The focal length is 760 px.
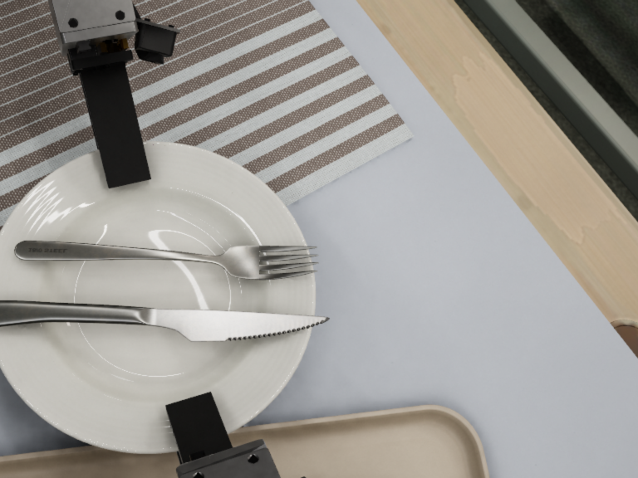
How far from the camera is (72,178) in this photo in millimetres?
508

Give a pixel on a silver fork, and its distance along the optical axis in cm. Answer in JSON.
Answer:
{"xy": [242, 266], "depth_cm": 51.2}

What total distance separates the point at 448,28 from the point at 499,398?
0.36 m

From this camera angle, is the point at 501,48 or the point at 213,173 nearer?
the point at 213,173

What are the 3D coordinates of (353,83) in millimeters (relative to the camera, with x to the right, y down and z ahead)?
(30, -134, 658)

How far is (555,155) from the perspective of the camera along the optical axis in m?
0.70

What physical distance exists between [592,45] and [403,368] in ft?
4.14

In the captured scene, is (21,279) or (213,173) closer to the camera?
(21,279)

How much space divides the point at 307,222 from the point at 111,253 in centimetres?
17.0

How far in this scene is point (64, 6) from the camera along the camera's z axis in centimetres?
42.7

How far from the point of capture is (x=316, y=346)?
0.56 m

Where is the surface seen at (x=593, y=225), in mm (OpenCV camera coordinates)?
(241, -12, 675)

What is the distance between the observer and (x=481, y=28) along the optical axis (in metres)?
1.58

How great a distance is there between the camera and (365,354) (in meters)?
0.57

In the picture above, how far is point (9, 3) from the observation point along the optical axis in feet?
2.07

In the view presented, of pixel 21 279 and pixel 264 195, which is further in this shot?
pixel 264 195

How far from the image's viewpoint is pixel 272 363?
0.49 m

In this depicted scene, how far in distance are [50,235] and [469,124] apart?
15.10 inches
